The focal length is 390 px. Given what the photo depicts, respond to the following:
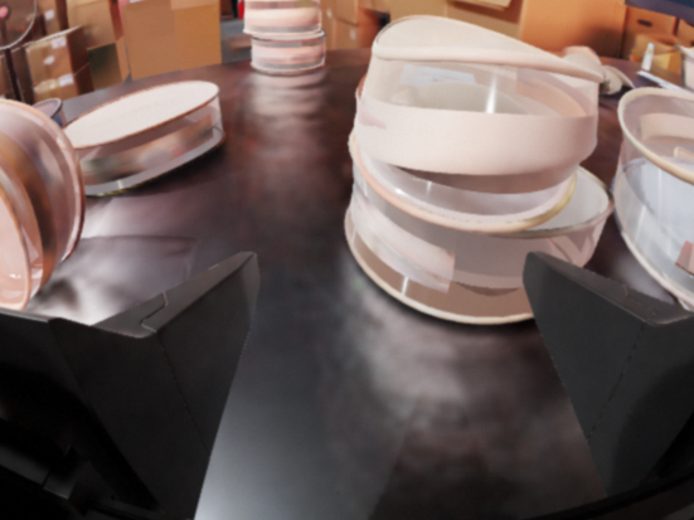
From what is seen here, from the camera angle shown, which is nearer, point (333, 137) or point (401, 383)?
point (401, 383)

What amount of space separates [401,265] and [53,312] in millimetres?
217

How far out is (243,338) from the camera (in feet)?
0.326

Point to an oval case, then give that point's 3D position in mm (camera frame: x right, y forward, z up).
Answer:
(141, 124), at (-174, 281, 109)

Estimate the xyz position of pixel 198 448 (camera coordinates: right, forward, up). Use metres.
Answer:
(-0.033, 0.074, -0.041)

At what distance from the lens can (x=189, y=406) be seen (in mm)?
72

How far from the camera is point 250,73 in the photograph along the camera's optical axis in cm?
58.3

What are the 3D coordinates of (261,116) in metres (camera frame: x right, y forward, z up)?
(-0.101, 0.423, 0.164)

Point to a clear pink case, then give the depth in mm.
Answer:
[528, 132], 120 mm

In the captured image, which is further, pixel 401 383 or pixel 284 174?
pixel 284 174

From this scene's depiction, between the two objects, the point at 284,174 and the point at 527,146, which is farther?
the point at 284,174

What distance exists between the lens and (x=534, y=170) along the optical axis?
0.408 ft

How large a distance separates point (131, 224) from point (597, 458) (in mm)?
305

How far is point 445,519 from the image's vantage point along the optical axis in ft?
0.404

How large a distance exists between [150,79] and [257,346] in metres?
0.644

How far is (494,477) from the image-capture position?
0.439ft

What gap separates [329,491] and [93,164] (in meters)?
0.294

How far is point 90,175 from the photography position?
27.8 centimetres

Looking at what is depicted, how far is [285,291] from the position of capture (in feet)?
0.712
